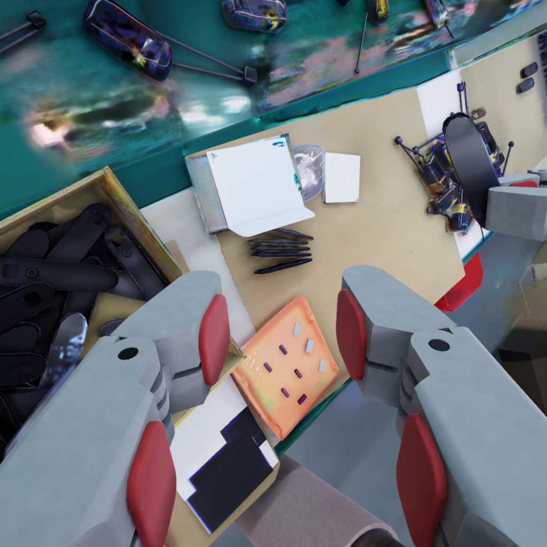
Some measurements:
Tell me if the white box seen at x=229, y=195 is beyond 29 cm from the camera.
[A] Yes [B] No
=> [A]
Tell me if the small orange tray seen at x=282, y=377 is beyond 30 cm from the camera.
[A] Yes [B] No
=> [A]
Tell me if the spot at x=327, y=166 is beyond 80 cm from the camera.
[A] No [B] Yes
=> [A]
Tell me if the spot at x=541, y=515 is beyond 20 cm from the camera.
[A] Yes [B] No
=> [B]
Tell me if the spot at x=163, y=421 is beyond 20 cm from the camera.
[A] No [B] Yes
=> [A]
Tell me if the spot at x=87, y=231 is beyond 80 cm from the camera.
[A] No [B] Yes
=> [A]
